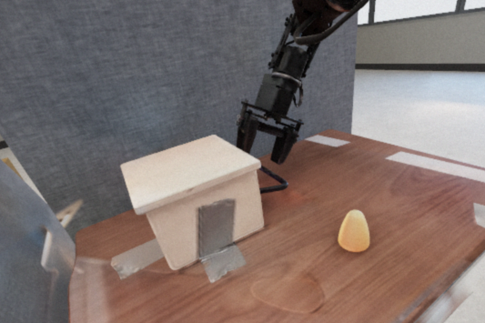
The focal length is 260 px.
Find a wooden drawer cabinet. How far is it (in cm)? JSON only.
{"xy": [185, 188], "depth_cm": 26.7}
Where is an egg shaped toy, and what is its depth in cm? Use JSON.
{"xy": [352, 242], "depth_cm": 28.5}
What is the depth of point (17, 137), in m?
0.339
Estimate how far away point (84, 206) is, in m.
0.413
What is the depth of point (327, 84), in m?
0.587
